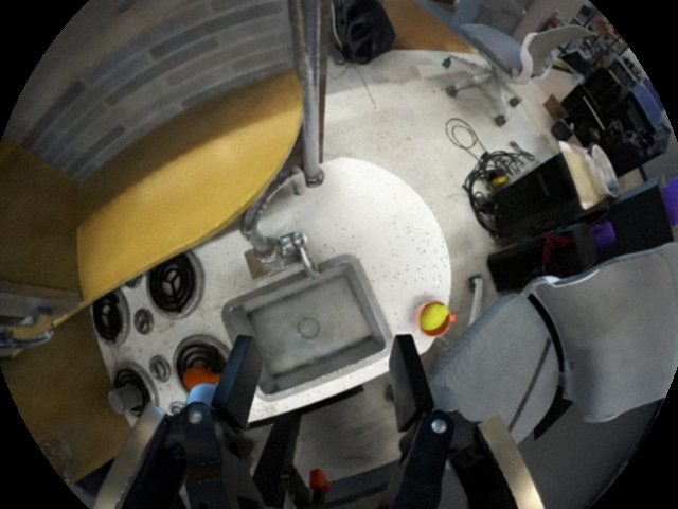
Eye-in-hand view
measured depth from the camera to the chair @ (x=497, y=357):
48.5 centimetres
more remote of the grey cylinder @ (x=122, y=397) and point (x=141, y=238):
the grey cylinder @ (x=122, y=397)
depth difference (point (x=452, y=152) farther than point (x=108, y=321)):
77.7 centimetres
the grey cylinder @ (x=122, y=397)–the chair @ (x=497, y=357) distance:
80.8 centimetres
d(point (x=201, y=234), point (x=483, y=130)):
157.8 centimetres
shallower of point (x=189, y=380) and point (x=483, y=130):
point (x=189, y=380)
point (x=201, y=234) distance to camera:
15.0 centimetres
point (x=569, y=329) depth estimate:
44.0 centimetres
